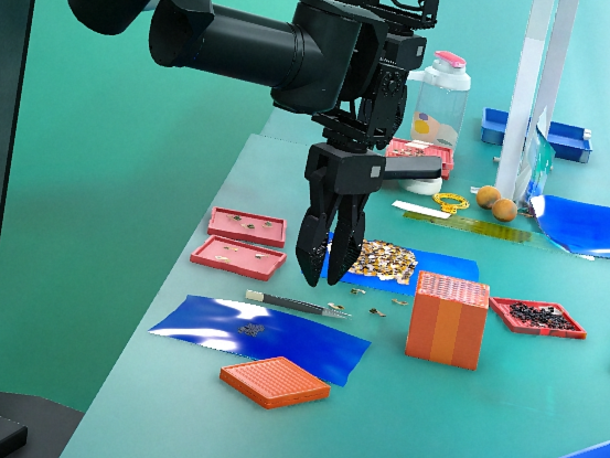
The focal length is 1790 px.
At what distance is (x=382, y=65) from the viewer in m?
2.06

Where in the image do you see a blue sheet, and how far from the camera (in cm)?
(281, 333), 203.6 cm

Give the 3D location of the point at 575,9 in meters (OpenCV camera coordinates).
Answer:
(0.423, -0.343, 2.800)

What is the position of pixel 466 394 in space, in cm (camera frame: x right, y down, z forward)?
(17.8, 18.3, 198.3)

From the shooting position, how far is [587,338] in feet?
7.35

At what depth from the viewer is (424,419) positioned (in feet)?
6.21

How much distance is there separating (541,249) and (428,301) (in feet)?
1.86

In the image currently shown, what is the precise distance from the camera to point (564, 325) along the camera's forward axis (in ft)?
7.40

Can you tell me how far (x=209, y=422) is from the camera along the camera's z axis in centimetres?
178.2

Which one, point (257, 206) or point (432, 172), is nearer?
point (257, 206)

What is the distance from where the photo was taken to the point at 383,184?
8.933 ft

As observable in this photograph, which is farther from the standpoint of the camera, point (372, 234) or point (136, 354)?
point (372, 234)

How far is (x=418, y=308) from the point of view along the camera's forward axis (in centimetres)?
204.1

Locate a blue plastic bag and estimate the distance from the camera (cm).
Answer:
[577, 237], 264.0 cm

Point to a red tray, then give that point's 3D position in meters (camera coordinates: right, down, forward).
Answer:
(515, 322), at (0.263, 0.117, 2.234)

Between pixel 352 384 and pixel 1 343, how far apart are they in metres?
1.97

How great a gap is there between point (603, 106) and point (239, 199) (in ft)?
4.17

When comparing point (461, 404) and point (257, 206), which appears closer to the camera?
point (461, 404)

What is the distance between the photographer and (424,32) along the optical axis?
396.0 centimetres

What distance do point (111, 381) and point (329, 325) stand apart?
1.182ft
